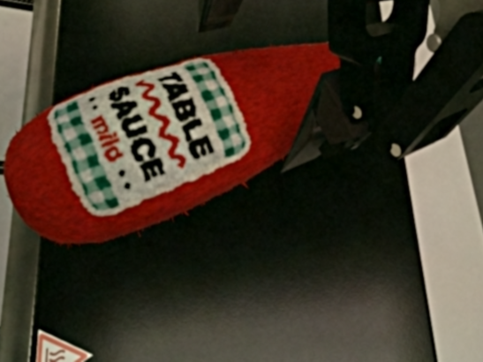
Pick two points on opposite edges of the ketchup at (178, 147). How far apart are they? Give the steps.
Actual size ~ 7.1 cm
Opposite edges: (155, 68), (196, 205)
Size in the image = sqrt((196 - 155)**2 + (205 - 68)**2) = 143 px
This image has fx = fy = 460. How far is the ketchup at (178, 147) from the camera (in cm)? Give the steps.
Depth = focal length * actual size / size in the image = 460 * 7.1 / 143 = 22.8 cm
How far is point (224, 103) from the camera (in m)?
0.221
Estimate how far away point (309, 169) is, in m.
0.284
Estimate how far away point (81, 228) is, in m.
0.207
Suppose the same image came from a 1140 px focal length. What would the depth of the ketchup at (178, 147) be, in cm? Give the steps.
Depth = focal length * actual size / size in the image = 1140 * 7.1 / 143 = 56.6 cm
